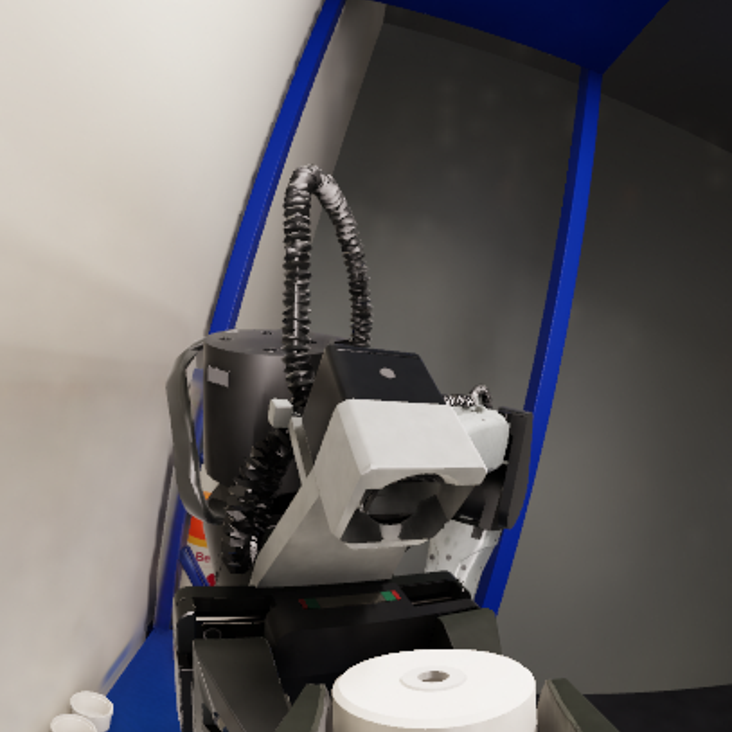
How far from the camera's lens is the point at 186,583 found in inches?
36.84

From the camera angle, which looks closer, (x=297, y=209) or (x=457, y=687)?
(x=457, y=687)

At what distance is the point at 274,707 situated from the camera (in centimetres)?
11.7

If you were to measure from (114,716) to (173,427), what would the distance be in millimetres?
548

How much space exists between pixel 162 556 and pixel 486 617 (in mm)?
711

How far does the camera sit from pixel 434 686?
0.10 metres

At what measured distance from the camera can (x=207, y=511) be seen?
0.654ft

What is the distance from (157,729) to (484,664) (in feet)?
2.00

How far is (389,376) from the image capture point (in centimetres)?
13.7

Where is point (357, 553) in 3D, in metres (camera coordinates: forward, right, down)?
(0.158, -0.003, 0.057)

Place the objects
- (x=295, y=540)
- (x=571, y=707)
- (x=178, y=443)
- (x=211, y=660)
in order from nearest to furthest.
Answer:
(x=571, y=707)
(x=211, y=660)
(x=295, y=540)
(x=178, y=443)

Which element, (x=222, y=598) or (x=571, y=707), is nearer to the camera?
(x=571, y=707)

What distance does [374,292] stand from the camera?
2067 millimetres

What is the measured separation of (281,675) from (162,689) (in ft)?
2.04

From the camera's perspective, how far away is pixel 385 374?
137mm

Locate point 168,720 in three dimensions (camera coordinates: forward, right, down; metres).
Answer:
(0.537, -0.249, 0.440)

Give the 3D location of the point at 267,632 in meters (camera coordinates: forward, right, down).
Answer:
(0.149, -0.031, 0.081)

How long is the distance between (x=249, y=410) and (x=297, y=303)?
5.3cm

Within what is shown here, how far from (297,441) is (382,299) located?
1.94 meters

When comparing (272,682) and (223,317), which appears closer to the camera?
(272,682)

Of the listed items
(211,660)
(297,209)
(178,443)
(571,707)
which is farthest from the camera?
(178,443)

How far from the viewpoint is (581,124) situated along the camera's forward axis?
2.800 ft

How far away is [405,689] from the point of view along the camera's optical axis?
0.331 feet
